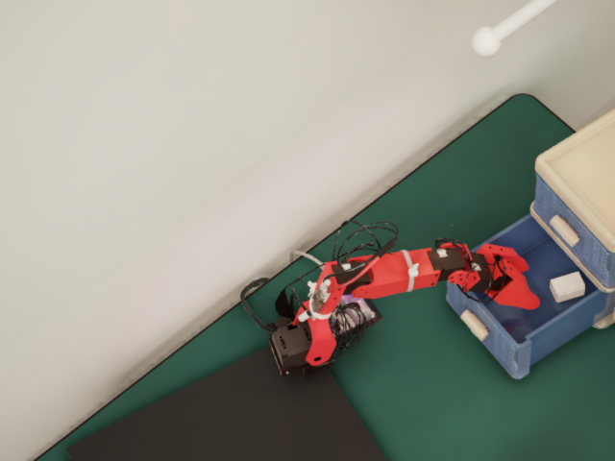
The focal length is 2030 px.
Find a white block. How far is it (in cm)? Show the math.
Pixel: (573, 284)
Endpoints: (551, 292), (583, 282)
Size in the image = sqrt((583 - 551)^2 + (292 - 282)^2) = 34 px
Real size ≈ 3.4 cm
Distance from the camera = focal length * real size / size in the image = 2030 * 3.4 / 34 = 203.0 cm
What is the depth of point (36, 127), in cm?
168.2
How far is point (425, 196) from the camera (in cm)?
218.8
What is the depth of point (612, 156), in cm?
200.6
